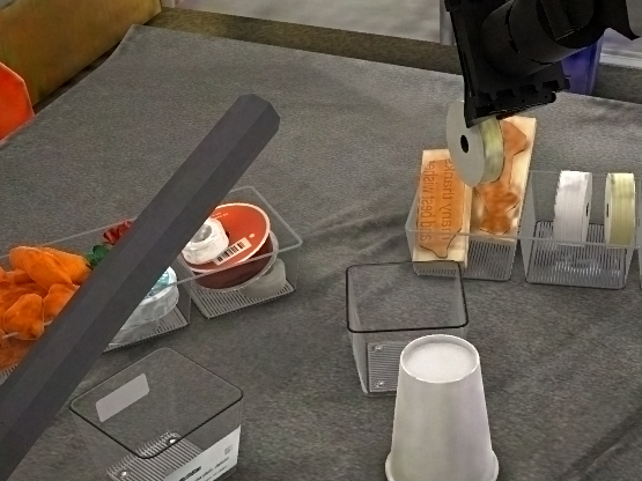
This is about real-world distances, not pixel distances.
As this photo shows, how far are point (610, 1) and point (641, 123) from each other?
0.713 meters

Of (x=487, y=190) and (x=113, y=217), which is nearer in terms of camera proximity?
(x=487, y=190)

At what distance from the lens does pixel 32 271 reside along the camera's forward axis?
3.856 ft

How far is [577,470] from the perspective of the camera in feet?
3.343

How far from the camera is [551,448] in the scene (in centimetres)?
104.4

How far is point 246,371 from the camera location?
45.56 inches

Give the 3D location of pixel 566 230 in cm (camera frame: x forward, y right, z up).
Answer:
(125.1, 24.1, 1.0)

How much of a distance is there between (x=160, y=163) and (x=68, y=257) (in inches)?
12.52

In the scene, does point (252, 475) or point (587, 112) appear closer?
point (252, 475)

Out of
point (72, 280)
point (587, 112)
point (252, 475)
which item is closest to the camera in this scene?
point (252, 475)

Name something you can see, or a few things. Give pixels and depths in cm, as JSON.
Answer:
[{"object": "white cup", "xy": [443, 406], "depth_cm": 95.3}, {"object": "clear bin", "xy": [212, 441], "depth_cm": 99.7}, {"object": "spool", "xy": [480, 167], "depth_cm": 108.3}]

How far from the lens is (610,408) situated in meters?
1.080

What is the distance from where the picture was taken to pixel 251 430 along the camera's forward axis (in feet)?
3.572

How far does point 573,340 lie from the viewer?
45.77 inches

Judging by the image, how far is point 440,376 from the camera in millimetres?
960

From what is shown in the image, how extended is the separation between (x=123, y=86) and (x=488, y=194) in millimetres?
597

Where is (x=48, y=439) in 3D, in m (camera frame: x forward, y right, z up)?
(1.098, -0.231, -0.169)

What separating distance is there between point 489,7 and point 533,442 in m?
0.355
